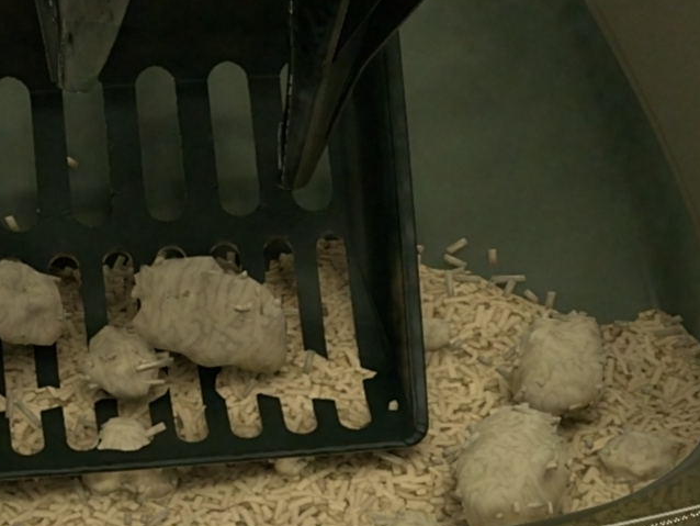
From the camera, how far is pixel (369, 501)? The scene depth at pixel (369, 501) is 72 centimetres.
Pixel (277, 407) is how far from the camera? Pixel (277, 407) is at a depth of 73 centimetres.
Is pixel (401, 309) nearer than 50 centimetres to the camera or not? Yes or no? No
i need the depth for pixel (325, 387) The estimated depth of pixel (325, 387) from the camera is 74 centimetres.
